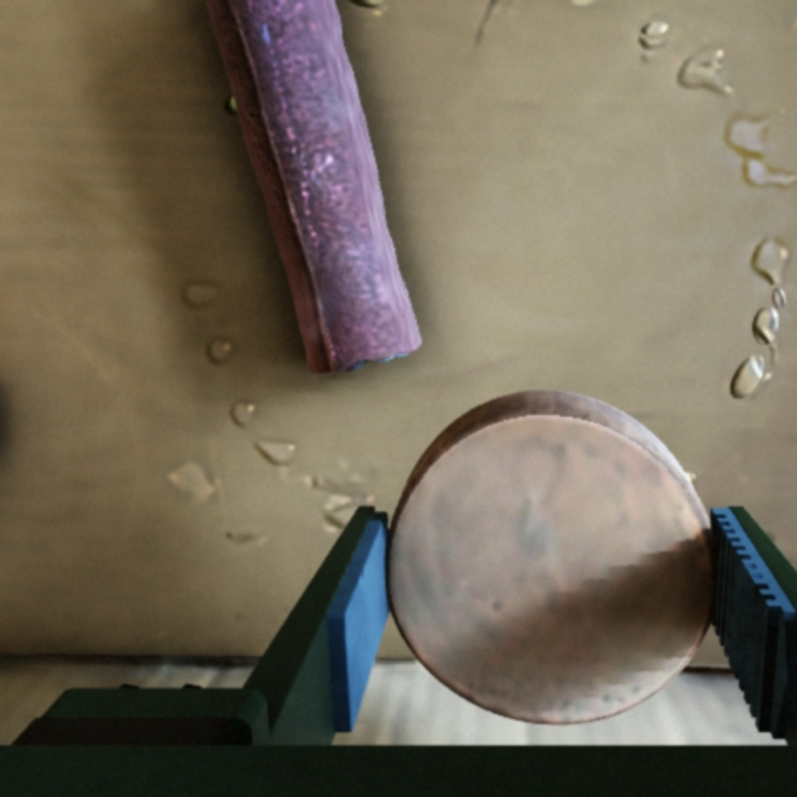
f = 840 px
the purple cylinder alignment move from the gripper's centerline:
Left: 2.4 inches / up: 3.7 inches
